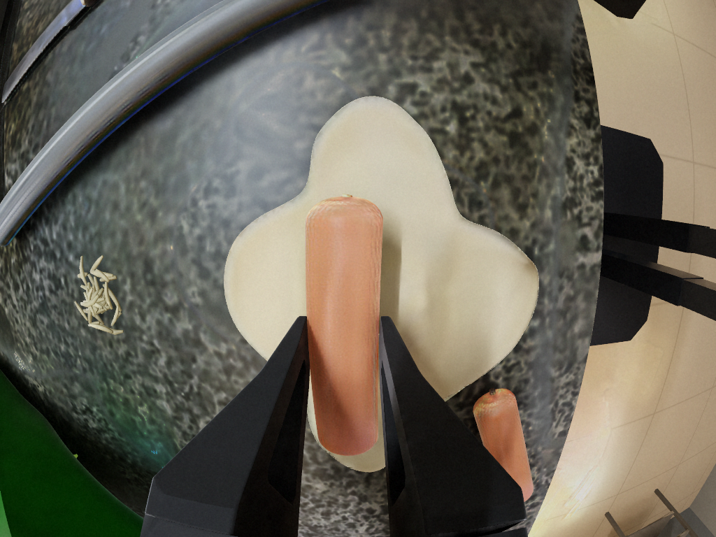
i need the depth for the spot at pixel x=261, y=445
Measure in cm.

Approximately 6.1 cm

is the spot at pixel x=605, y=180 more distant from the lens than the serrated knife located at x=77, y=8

Yes

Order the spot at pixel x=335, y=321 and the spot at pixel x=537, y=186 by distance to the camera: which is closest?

The spot at pixel x=335, y=321

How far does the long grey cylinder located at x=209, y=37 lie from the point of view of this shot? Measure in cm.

Approximately 11.4 cm

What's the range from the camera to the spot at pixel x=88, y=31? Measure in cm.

Approximately 12.7 cm

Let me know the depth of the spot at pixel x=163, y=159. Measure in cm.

Approximately 14.5 cm

